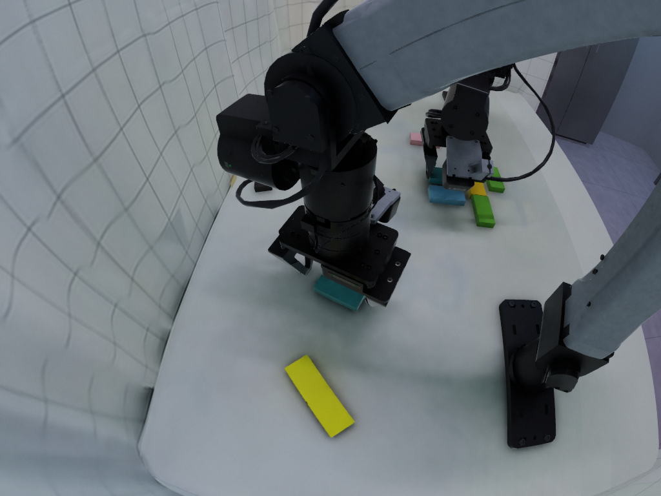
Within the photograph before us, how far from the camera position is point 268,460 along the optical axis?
0.269m

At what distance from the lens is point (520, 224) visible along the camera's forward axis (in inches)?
17.55

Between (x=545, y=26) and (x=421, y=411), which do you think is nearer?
(x=545, y=26)

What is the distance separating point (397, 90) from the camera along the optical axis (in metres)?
0.120

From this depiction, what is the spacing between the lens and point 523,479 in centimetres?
22.8

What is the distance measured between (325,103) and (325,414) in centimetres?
29.4

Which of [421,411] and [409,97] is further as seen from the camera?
[421,411]

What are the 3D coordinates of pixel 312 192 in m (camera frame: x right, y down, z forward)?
(-0.013, -0.039, 0.210)

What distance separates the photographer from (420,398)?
11.99 inches

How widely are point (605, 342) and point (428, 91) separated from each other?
22.9 centimetres

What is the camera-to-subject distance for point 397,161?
541 millimetres

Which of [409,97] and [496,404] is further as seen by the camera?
[496,404]

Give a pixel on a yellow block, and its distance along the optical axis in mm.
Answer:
(321,398), 300 mm

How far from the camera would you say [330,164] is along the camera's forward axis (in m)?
0.162

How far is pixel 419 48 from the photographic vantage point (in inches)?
4.01

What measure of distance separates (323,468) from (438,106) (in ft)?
2.565

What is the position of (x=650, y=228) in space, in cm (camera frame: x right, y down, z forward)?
(18.9, -1.2, 10.4)

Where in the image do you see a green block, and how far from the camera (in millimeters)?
(483, 220), 436 millimeters

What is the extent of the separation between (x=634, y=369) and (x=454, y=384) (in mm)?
344
